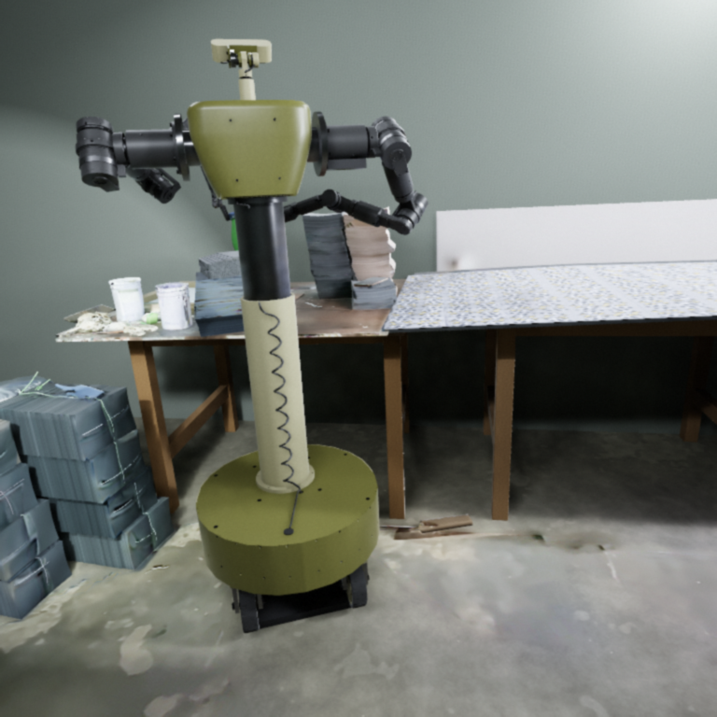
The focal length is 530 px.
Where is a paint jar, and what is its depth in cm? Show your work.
Pixel: (176, 311)
Endpoints: (171, 282), (176, 329)
Apparent size = √((176 - 171)² + (329 - 282)²) = 47 px
True size ≈ 17.5 cm
Distance = focal length × true size / apparent size = 530 × 17.5 / 47 = 197.3 cm
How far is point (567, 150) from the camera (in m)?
2.356
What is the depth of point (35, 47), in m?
2.629
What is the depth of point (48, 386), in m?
1.876
